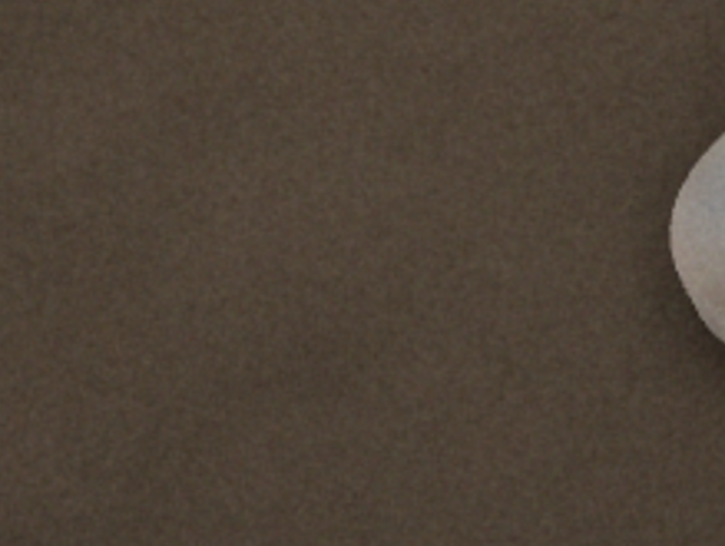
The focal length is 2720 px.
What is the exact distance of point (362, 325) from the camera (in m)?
0.413

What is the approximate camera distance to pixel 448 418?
1.283 ft

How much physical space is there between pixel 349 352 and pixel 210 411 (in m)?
0.023

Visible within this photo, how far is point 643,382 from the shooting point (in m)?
0.379

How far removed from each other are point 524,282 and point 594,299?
13 mm

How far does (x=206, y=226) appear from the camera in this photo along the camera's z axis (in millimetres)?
446

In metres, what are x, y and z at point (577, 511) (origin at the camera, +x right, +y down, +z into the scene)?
(0.029, 0.032, 0.368)

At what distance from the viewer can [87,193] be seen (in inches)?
18.34

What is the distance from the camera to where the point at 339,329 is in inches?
16.31

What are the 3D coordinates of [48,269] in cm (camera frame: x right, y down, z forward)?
(-5.3, -0.1, 45.6)

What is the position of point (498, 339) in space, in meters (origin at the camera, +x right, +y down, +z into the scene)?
(0.020, 0.010, 0.398)

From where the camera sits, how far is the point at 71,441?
0.423 meters

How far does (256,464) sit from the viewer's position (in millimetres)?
402

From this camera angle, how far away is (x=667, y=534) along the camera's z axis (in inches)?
14.13

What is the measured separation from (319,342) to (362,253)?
0.018 meters

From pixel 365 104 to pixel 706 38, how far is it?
0.196ft
